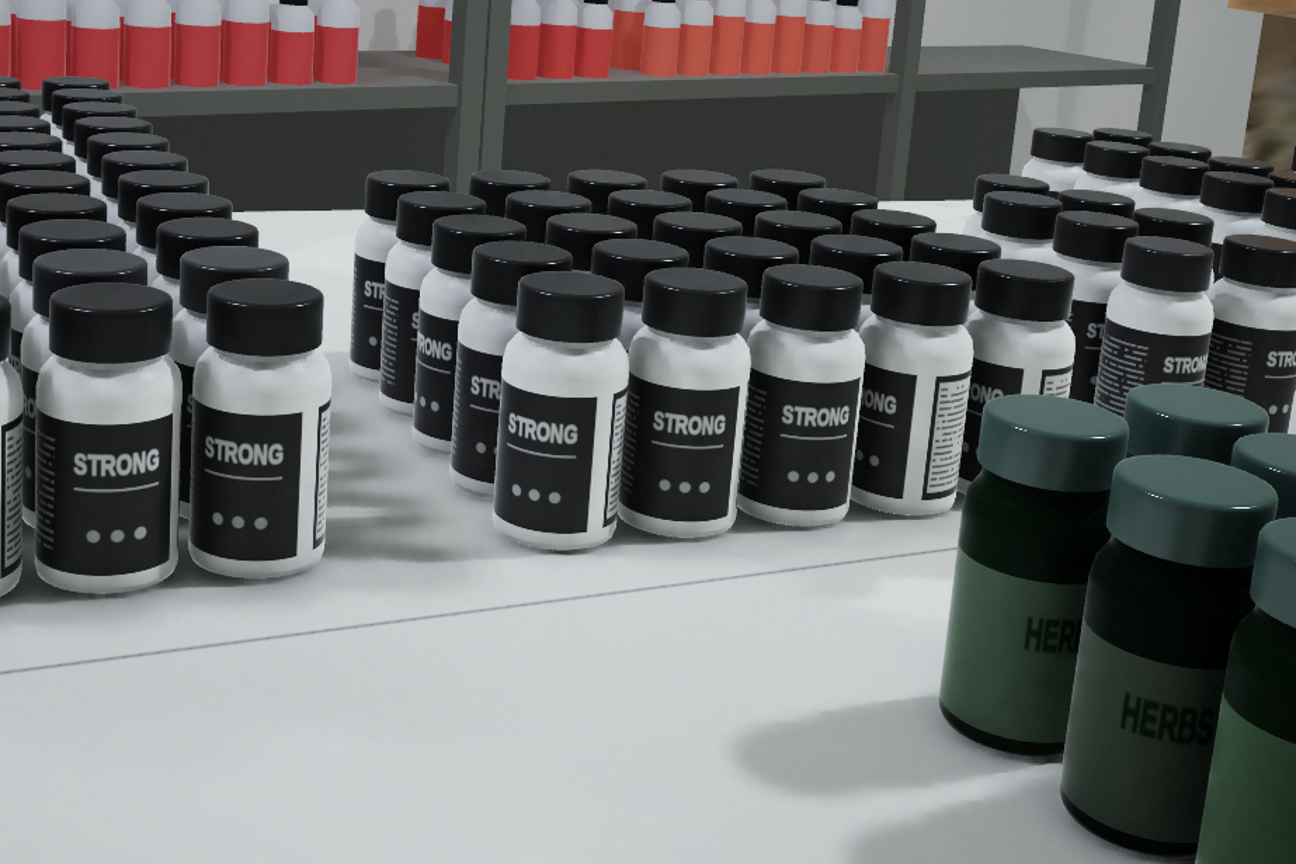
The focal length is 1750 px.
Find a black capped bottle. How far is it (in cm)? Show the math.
Location: (692, 408)
Edges: (677, 536), (695, 268)
Span in the image = √((695 − 677)² + (536 − 268)²) = 269 px
True span ≈ 10.6 cm
Distance from the camera = focal length × true span ÷ span in the image = 1750 × 10.6 ÷ 269 = 69.0 cm
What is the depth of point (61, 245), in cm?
67.6
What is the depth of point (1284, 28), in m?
1.734
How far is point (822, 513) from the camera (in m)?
0.712
